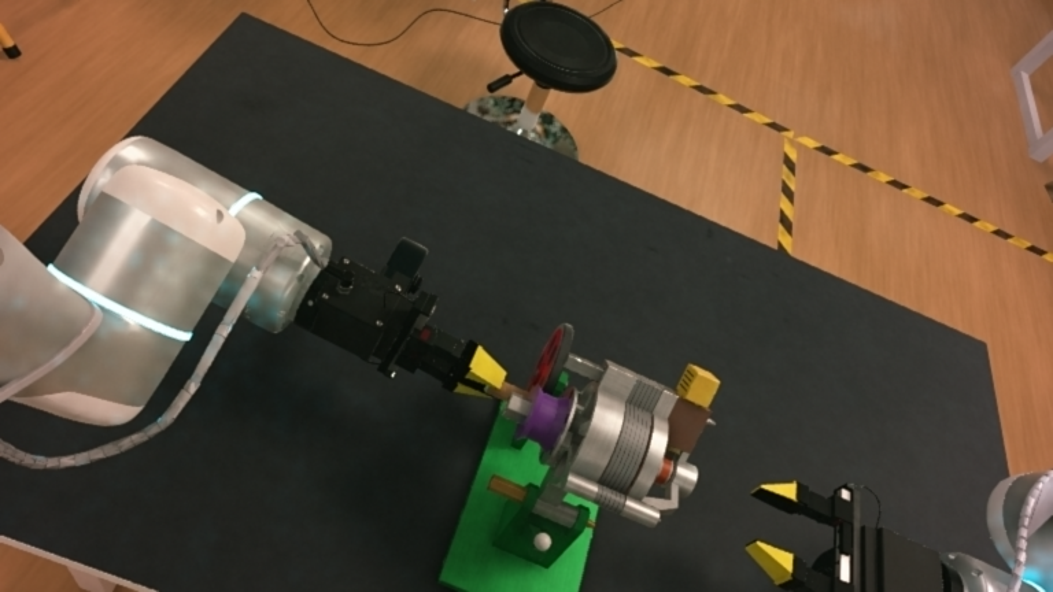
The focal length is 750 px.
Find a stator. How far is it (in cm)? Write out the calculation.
Pixel: (617, 470)
Opposite edges: (606, 509), (651, 379)
Size in pixels = √((651 − 606)² + (509 − 379)²) = 138 px
True size ≈ 11.3 cm
Depth = focal length × true size / size in pixels = 750 × 11.3 / 138 = 61.4 cm
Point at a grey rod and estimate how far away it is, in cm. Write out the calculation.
Pixel: (586, 366)
Opposite edges: (564, 359), (601, 375)
Size in pixels = √((601 − 564)² + (375 − 359)²) = 40 px
True size ≈ 3.5 cm
Depth = focal length × true size / size in pixels = 750 × 3.5 / 40 = 65.6 cm
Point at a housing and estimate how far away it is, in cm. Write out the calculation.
Pixel: (671, 413)
Opposite edges: (648, 525), (687, 400)
Size in pixels = √((687 − 648)² + (525 − 400)²) = 131 px
True size ≈ 10.9 cm
Depth = focal length × true size / size in pixels = 750 × 10.9 / 131 = 62.4 cm
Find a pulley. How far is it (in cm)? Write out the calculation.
Pixel: (543, 421)
Opposite edges: (504, 406), (567, 429)
Size in pixels = √((567 − 504)² + (429 − 406)²) = 67 px
True size ≈ 5.8 cm
Depth = focal length × true size / size in pixels = 750 × 5.8 / 67 = 64.9 cm
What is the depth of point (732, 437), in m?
0.903
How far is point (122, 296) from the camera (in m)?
0.491
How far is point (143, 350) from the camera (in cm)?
50.4
